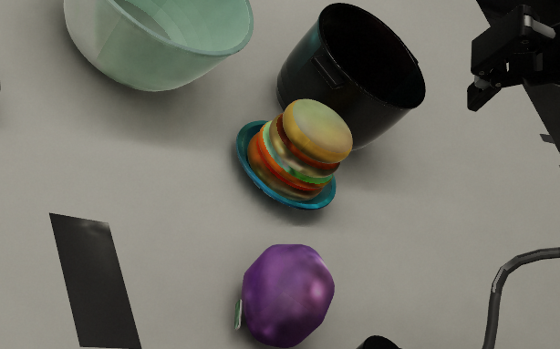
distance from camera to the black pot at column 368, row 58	112.4cm
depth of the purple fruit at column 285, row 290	84.4cm
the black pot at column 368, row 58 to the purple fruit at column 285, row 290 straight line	34.7cm
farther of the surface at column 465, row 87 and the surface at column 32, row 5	the surface at column 465, row 87
